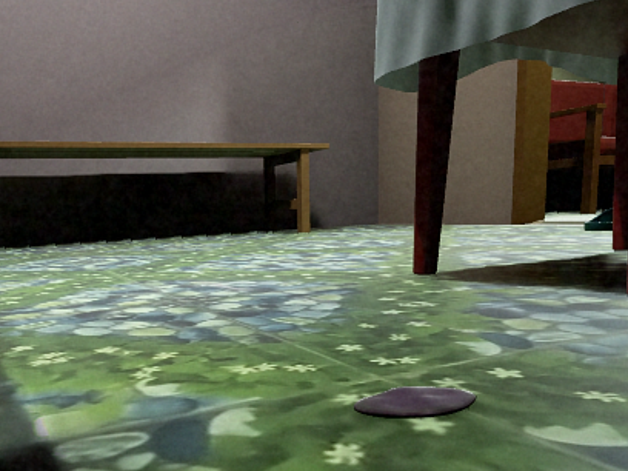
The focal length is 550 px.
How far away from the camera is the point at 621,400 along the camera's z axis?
1.114ft

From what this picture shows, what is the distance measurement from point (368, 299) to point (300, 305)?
92 millimetres

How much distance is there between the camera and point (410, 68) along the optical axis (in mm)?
1011

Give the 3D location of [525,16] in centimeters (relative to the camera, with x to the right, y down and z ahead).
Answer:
(24.3, -25.6, 74.7)

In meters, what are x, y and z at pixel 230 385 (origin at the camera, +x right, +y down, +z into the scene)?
(-0.057, 0.102, 0.358)

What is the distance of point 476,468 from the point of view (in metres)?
0.247

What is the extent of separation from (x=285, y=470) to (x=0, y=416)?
7.24 inches

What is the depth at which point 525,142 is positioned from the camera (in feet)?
8.871

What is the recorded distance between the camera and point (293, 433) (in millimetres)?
280

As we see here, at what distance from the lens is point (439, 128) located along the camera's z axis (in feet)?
3.033

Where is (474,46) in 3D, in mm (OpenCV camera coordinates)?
(275, -330, 1096)

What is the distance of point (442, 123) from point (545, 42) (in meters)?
0.319

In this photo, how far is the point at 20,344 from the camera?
0.475 meters

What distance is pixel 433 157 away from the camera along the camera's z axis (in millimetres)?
926

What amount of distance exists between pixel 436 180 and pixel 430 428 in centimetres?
67.7

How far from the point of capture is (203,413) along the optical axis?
0.305 m
